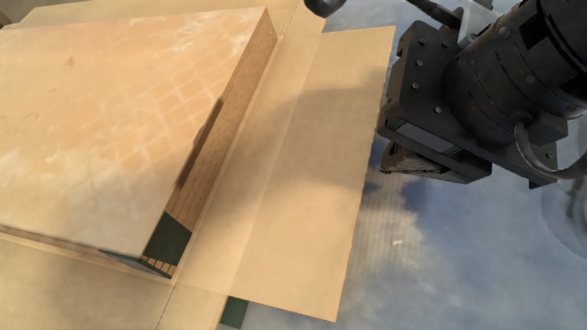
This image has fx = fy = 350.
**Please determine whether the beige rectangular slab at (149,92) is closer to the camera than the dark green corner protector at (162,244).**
No.

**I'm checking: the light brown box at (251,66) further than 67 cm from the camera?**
No.

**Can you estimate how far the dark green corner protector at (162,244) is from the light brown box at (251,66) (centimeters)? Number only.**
21.3

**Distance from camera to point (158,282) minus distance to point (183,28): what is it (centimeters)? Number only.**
-13.3

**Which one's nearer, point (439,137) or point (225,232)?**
point (439,137)

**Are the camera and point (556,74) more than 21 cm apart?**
No.

